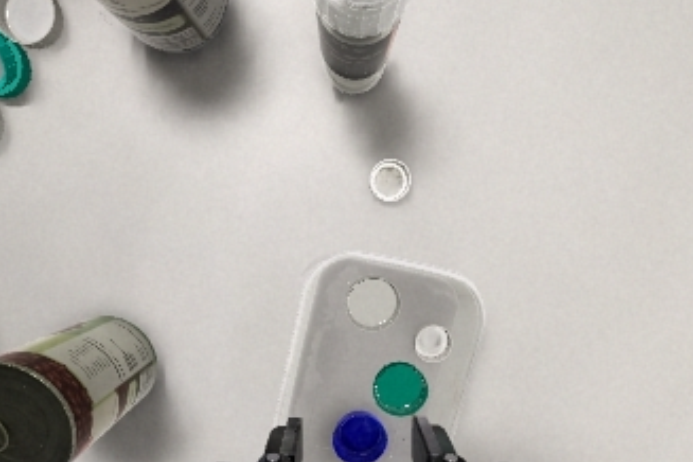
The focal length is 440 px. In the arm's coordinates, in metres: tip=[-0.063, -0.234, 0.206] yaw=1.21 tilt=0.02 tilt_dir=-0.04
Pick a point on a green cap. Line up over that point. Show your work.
Green cap: at (410, 384)
Spot straight below the gripper: (350, 354)
Gap right in the picture ≈ 0.045 m
Gap up in the picture ≈ -0.024 m
Picture right, in the arm's axes = (cos(yaw), sin(yaw)) = (cos(1.21), sin(1.21)) = (0.353, 0.936)
Picture up, in the arm's axes = (-sin(yaw), cos(yaw)) = (-0.936, 0.353)
Move = gap right * picture right + gap up * picture up = 0.045 * (0.353, 0.936) + (-0.024) * (-0.936, 0.353) = (0.038, 0.034) m
Target = tip + move = (-0.063, -0.234) + (0.038, 0.034) = (-0.025, -0.200) m
Length of the move = sqrt(0.038^2 + 0.034^2) = 0.051 m
Already lined up (within 0.02 m)? 0.051 >= 0.02, so no
